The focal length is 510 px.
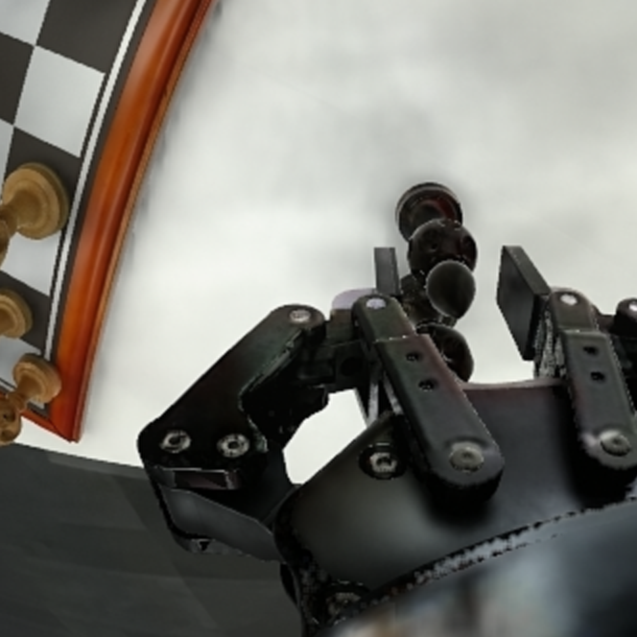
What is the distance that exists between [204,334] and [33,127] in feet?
0.44

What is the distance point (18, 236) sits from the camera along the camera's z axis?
0.732ft

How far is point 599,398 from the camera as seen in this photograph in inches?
3.24

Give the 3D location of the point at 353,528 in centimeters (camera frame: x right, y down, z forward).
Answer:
(0.5, 3.1, 7.1)

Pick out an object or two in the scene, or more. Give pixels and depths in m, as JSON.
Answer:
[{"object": "tan rook", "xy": [35, 371], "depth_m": 0.253}]

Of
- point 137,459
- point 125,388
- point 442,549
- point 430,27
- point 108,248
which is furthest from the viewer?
point 137,459

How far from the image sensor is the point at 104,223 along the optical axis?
21.6cm

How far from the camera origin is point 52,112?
191mm

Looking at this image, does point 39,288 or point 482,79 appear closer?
point 482,79

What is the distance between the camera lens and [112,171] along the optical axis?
203mm

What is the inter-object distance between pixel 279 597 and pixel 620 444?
198.3 centimetres

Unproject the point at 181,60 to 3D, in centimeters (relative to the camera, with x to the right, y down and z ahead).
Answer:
(-5.7, -10.3, 18.3)

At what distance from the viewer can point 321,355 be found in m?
0.12

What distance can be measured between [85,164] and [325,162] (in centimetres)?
10.7

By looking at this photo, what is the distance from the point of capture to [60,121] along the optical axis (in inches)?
7.59

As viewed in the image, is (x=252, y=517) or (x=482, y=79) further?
(x=482, y=79)

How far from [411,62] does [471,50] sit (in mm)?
26

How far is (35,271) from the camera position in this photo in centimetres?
23.2
